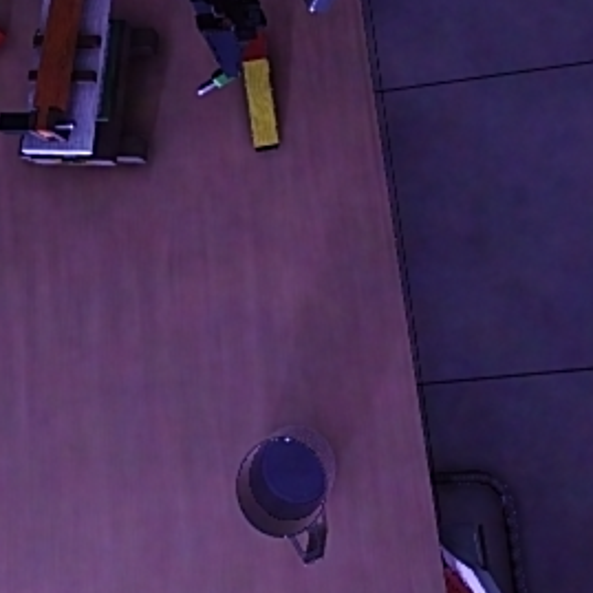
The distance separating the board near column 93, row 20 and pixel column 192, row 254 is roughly 26.8 centimeters.
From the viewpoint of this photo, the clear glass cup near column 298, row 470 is 69.6 centimeters away.
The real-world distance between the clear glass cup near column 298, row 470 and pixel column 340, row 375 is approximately 10.2 centimeters.
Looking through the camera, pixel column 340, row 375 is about 75.0 centimeters away.
